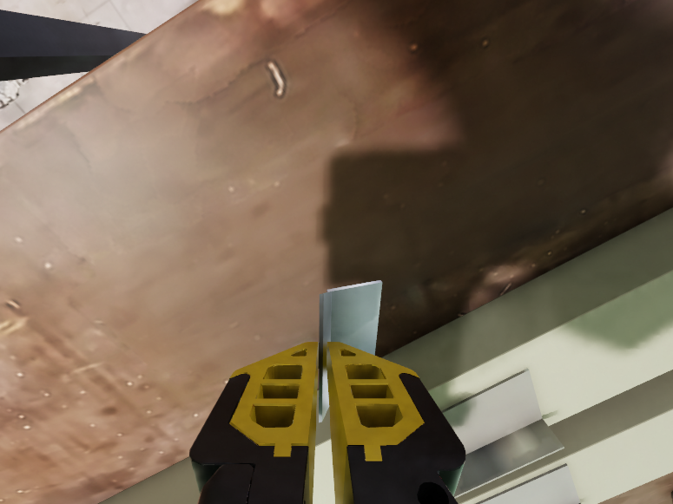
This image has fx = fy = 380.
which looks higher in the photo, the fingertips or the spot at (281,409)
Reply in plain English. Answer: The fingertips are higher in the photo.
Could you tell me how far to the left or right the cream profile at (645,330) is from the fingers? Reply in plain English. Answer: Lining my fingers up with the cream profile at (645,330) takes a sideways move of 17.4 centimetres right.
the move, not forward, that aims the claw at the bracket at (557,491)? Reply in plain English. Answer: The in-plane displacement between the gripper axis and the bracket at (557,491) amounts to 16.4 centimetres right and 16.9 centimetres down.
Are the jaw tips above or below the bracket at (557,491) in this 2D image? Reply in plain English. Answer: The jaw tips appear above the bracket at (557,491) in the 2D image.
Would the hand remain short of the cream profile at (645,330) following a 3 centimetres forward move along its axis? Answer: Yes.
